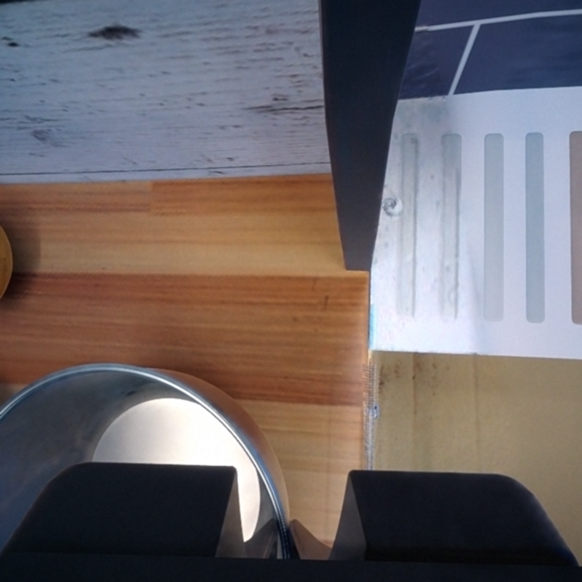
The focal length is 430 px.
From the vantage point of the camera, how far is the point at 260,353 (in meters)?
0.203

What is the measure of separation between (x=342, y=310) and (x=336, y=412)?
46mm

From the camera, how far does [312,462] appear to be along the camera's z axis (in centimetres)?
19.5

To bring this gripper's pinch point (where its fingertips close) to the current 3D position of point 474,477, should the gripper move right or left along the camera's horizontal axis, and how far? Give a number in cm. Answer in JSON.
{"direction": "right", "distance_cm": 2.3}

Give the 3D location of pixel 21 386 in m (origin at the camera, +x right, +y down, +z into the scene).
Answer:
(-0.139, 0.049, 0.222)

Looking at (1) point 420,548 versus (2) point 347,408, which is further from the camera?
(2) point 347,408

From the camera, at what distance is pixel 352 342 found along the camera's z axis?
0.644ft

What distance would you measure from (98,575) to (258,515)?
0.492ft

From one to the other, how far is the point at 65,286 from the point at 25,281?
24 mm

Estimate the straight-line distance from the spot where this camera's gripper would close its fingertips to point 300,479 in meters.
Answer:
0.050

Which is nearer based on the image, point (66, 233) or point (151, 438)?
point (151, 438)

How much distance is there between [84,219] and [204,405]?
14.5cm

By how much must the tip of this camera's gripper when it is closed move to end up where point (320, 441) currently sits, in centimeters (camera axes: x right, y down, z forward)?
(1.6, -1.3, 5.0)

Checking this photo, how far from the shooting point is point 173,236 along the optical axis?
0.704ft

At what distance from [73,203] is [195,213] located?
68 mm

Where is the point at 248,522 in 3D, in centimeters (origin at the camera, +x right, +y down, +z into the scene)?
(-1.7, 9.1, 17.0)

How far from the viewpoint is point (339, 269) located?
200mm

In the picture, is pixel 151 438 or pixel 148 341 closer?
pixel 151 438

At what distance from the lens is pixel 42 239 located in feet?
0.744

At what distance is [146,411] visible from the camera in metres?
0.178

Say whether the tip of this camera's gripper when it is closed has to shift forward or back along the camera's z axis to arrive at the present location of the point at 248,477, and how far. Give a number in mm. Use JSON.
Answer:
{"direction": "forward", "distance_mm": 25}

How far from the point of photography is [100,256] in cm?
22.0

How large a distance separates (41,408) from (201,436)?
0.196 ft

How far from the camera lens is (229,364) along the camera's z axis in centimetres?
20.5

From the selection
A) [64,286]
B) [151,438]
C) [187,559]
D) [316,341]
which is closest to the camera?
[187,559]

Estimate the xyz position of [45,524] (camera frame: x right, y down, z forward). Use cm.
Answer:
(-2.3, 2.1, 4.0)

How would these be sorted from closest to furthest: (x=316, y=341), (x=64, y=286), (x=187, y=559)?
(x=187, y=559) < (x=316, y=341) < (x=64, y=286)
